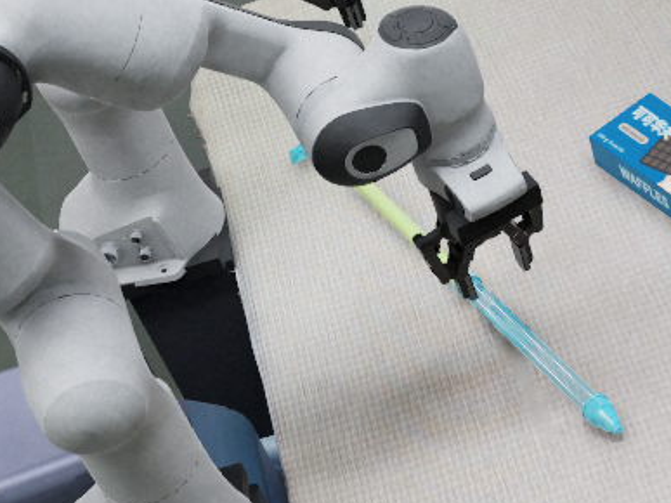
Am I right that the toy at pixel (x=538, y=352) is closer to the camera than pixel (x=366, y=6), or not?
Yep.
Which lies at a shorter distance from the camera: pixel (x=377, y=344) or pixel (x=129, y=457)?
Pixel (x=129, y=457).
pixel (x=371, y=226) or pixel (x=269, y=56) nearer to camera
Pixel (x=269, y=56).
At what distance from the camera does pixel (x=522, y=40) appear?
About 2.40 m.
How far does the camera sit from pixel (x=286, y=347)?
About 2.14 m.
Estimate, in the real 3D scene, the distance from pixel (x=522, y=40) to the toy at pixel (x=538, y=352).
About 0.57 m.
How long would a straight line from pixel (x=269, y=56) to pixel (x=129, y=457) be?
About 0.40 m.
